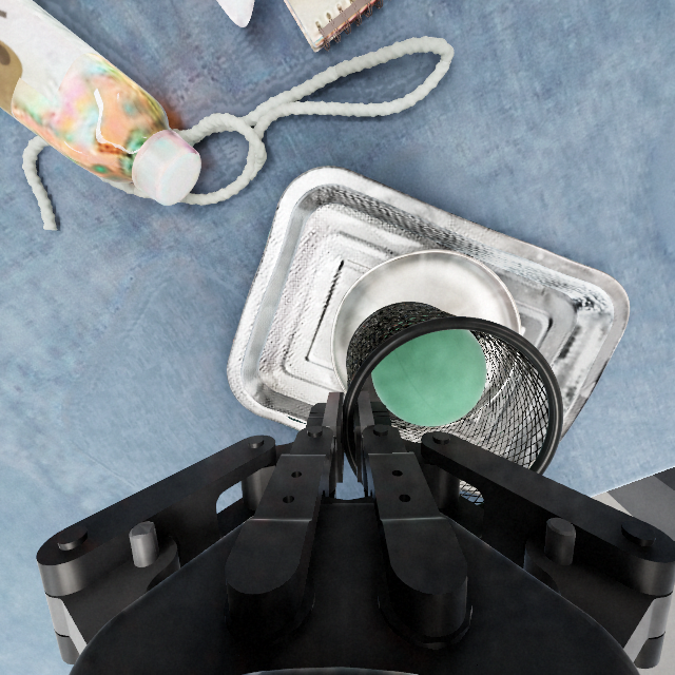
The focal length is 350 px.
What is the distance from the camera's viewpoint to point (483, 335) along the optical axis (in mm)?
178

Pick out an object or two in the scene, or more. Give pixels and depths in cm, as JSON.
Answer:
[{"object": "black mesh pen cup", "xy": [357, 357], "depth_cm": 17.3}, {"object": "braided cord", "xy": [230, 124], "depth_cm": 21.7}]

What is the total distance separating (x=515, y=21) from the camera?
8.62 inches

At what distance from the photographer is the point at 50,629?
356 mm

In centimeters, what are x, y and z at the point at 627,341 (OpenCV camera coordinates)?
(22.1, 0.3, 26.4)

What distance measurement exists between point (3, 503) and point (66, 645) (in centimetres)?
37.0

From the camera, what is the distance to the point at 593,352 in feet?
0.82

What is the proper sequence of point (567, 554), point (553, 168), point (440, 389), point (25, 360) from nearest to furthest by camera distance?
point (567, 554)
point (440, 389)
point (553, 168)
point (25, 360)

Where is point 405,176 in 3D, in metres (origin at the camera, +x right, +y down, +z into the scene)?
(0.048, -0.113, 0.243)

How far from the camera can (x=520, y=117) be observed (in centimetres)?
23.1

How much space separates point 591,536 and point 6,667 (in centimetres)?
59.5

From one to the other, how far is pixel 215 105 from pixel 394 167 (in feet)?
0.42

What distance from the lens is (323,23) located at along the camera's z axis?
0.698 feet

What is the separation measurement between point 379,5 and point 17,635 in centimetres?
64.6

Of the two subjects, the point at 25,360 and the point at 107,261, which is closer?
the point at 107,261

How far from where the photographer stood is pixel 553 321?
10.26 inches

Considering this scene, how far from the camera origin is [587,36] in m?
0.22

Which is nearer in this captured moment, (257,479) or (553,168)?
(257,479)
